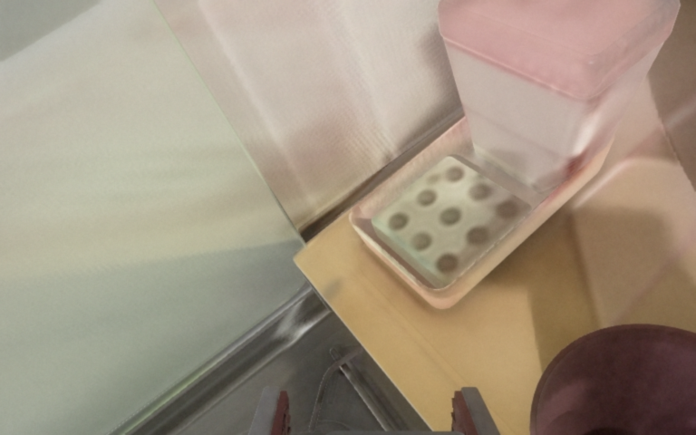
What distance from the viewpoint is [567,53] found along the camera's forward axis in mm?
237

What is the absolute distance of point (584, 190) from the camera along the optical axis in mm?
351

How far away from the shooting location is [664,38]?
252 millimetres

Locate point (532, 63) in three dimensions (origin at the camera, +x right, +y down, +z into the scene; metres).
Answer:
(0.105, -0.088, 0.258)

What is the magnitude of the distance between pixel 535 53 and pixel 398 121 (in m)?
0.159

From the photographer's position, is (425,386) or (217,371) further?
(217,371)

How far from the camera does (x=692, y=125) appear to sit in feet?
1.175

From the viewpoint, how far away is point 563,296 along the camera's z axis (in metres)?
0.307

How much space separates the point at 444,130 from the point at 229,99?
21.3 cm

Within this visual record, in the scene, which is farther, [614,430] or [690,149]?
[690,149]

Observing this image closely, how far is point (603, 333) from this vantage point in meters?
0.192

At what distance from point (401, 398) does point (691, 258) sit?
0.749 feet

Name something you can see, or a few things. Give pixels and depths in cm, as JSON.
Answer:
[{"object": "pink soap dispenser", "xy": [568, 140], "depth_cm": 28.1}, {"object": "pan support", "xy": [354, 380], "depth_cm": 37.7}]

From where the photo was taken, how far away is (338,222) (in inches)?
15.54

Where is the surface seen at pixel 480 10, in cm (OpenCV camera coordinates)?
(8.2, -12.7, 27.8)

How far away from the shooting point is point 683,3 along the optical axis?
443 millimetres

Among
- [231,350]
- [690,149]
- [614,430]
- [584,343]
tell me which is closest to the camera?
[584,343]

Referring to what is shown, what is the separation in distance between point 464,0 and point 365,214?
0.169 metres
